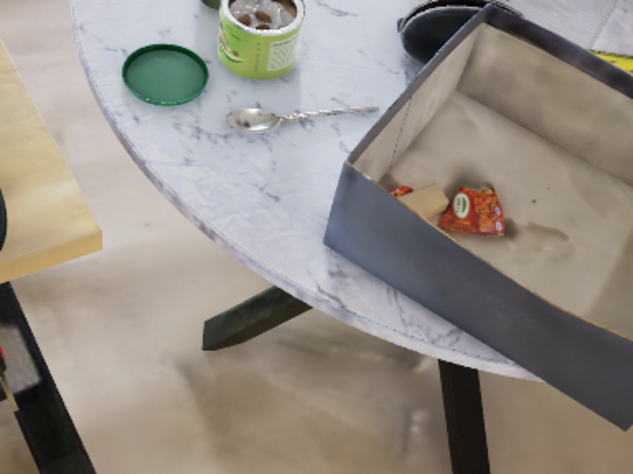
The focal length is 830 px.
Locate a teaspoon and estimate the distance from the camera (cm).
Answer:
(241, 120), 82.5 cm

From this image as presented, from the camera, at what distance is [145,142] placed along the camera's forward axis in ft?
2.616

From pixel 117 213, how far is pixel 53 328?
27.6 cm

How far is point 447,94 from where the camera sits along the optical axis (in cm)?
87.8

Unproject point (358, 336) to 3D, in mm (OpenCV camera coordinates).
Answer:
(78, 186, 1545)

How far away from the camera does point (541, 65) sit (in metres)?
0.823

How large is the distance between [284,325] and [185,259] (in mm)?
232

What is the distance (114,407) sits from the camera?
1393mm

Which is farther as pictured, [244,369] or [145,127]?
[244,369]

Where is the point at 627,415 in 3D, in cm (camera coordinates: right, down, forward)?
(25.4, 14.6, 67.2)

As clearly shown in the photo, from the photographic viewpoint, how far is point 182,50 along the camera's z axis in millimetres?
872

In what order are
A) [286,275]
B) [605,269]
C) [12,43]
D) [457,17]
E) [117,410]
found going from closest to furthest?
[286,275] < [605,269] < [457,17] < [117,410] < [12,43]

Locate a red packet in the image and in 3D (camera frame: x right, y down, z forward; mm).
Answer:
(488, 198), at (168, -38, 806)

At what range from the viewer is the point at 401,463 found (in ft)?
4.624

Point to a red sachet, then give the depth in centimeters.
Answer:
(462,223), 78.2 centimeters

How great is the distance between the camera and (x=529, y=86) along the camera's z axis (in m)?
0.846

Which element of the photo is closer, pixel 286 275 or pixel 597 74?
pixel 286 275

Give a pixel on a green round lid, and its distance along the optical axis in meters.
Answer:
(164, 78), 0.848 meters

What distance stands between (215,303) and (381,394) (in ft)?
1.142

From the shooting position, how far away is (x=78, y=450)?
125.5 centimetres

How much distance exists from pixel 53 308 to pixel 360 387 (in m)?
0.565

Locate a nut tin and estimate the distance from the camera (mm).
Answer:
[262, 46], 830 mm
